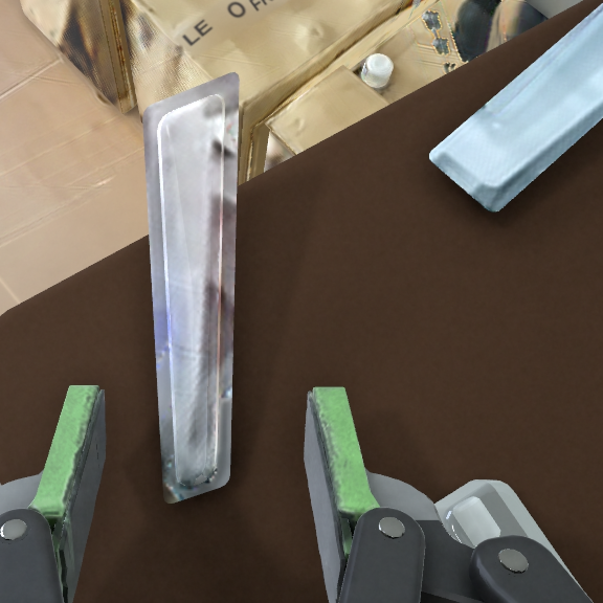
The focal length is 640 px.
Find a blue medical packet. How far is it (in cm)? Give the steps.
Position in the image: (529, 108)
Edge pixels: (518, 75), (575, 141)
Apparent size = sqrt((575 - 518)^2 + (141 - 75)^2) = 87 px
Physical size ≈ 2.7 cm
Distance from the camera = focal length * physical size / apparent size = 640 * 2.7 / 87 = 19.9 cm
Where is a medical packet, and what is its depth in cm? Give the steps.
Position in the image: (187, 194)
Edge pixels: (181, 500), (191, 88)
Apparent size = sqrt((191 - 181)^2 + (500 - 88)^2) = 412 px
Physical size ≈ 10.7 cm
Distance from the camera = focal length * physical size / apparent size = 640 * 10.7 / 412 = 16.6 cm
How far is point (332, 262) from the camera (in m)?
0.20
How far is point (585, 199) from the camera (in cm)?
20.5
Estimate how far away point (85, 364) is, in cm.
18.6
